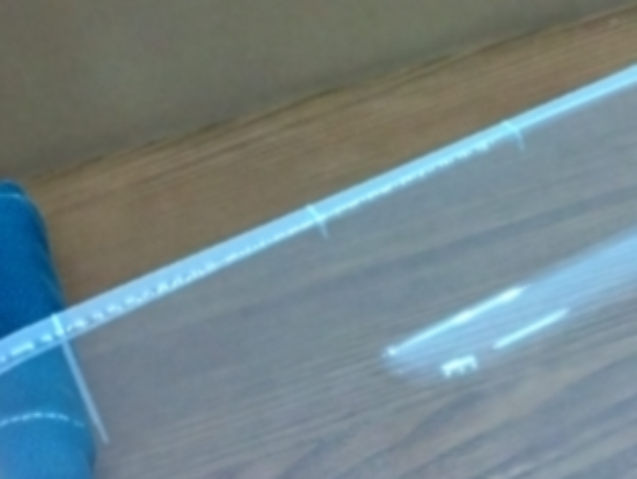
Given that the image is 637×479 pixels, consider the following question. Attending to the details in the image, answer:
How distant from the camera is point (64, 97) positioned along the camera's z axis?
0.625 metres

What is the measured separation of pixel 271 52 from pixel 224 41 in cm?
2.3

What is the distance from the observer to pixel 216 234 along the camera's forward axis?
0.559m

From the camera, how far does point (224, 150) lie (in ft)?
2.040

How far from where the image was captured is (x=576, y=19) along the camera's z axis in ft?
2.160

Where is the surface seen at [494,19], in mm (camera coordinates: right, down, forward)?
(87, -109, 648)

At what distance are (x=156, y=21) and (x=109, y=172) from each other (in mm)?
74

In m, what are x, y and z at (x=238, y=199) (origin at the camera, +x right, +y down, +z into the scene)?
(-0.034, -0.017, 0.580)

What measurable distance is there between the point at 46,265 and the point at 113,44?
0.444 ft

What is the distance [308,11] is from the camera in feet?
2.057

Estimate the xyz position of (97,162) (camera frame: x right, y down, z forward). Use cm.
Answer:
(-10.4, -3.7, 64.0)

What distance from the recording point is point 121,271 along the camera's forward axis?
55.1cm

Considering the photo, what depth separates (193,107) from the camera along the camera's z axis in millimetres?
640

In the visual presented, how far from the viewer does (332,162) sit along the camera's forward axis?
1.931ft

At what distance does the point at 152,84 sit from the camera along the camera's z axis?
24.81 inches
